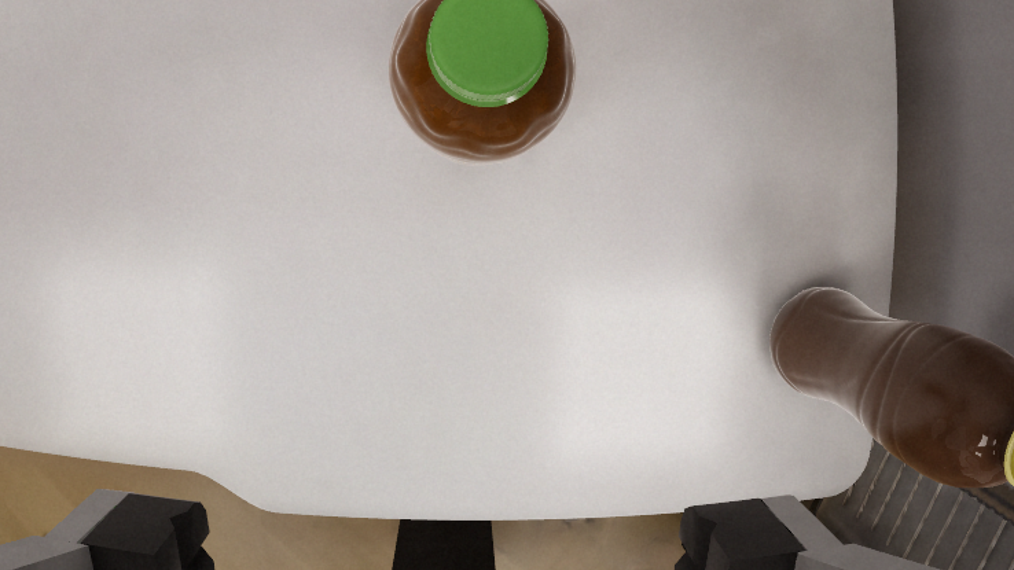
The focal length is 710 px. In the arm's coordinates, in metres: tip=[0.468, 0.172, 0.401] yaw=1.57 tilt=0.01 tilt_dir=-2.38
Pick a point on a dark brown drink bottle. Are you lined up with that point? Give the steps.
Dark brown drink bottle: pixel (947, 407)
Going straight down, the gripper lands at: (455, 260)
Error right in the picture ≈ 0.190 m
Error up in the picture ≈ -0.037 m
Picture right, in the arm's axes = (cos(yaw), sin(yaw)) = (cos(1.57), sin(1.57)) = (0.001, 1.000)
Picture up, in the arm's axes = (-sin(yaw), cos(yaw)) = (-1.000, 0.001)
Move = error right × picture right + error up × picture up = 0.190 × (0.001, 1.000) + (-0.037) × (-1.000, 0.001) = (0.037, 0.190) m
Target = tip + move = (0.468, 0.172) + (0.037, 0.190) = (0.505, 0.362) m
Length of the move = √(0.037² + 0.190²) = 0.194 m
Lined up (within 0.02 m)? 0.194 ≥ 0.02, so no
